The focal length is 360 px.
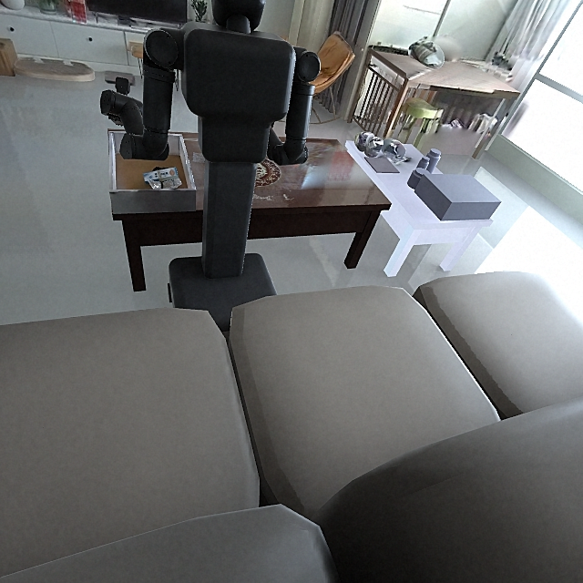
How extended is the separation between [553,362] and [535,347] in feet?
0.273

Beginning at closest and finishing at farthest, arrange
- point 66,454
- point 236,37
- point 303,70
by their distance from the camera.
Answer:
point 66,454 → point 236,37 → point 303,70

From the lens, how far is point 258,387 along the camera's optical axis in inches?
45.32

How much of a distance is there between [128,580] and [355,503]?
1.128 feet

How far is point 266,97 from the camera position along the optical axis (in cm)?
113.4

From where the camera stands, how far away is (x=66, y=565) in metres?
0.416

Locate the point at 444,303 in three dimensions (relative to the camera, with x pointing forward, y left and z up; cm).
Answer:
(161.3, -69.1, -5.5)

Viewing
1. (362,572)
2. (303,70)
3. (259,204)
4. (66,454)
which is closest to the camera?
(362,572)

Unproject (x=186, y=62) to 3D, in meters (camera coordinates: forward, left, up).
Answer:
(1.027, 0.301, 0.656)

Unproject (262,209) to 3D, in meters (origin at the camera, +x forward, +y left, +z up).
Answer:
(1.698, 0.136, 0.386)

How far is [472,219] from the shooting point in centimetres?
215.2

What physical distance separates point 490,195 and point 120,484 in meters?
2.302

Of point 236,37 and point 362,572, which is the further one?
point 236,37

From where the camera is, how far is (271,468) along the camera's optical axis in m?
1.006

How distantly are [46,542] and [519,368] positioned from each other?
1.600 m

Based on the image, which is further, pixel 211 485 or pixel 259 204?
pixel 259 204

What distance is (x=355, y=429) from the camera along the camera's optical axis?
1113mm

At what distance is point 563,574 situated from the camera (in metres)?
0.488

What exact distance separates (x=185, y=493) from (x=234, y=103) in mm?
1118

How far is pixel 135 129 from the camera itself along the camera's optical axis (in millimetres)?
1250

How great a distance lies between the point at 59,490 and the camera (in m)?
0.857

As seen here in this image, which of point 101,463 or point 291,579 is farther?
point 101,463

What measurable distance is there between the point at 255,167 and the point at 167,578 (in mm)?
1212
